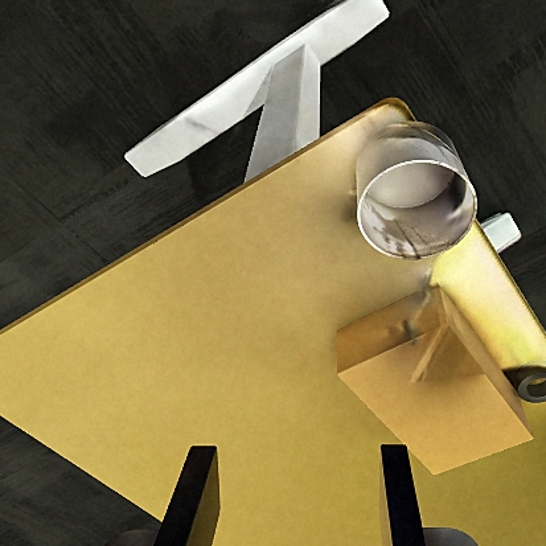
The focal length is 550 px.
| farther from lens, the open cylindrical container seen at [425, 164] or the point at [152, 472] | The point at [152, 472] |
| camera depth of the brown box seen at [411, 336] | 53.3 cm |
| front-most of the point at [143, 348], the point at [52, 119] | The point at [143, 348] |
